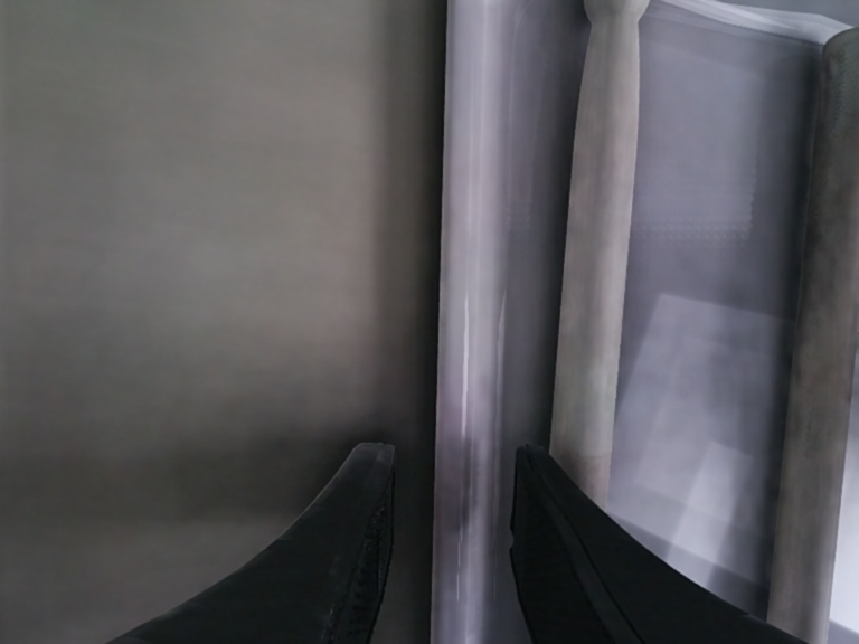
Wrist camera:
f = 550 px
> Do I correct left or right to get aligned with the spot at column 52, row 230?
Left
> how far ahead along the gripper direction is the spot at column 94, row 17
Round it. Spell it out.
Two centimetres
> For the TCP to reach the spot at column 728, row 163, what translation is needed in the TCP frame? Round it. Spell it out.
Right eight centimetres, up seven centimetres, forward six centimetres
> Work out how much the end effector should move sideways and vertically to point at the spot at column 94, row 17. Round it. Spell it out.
Left seven centimetres, up nine centimetres
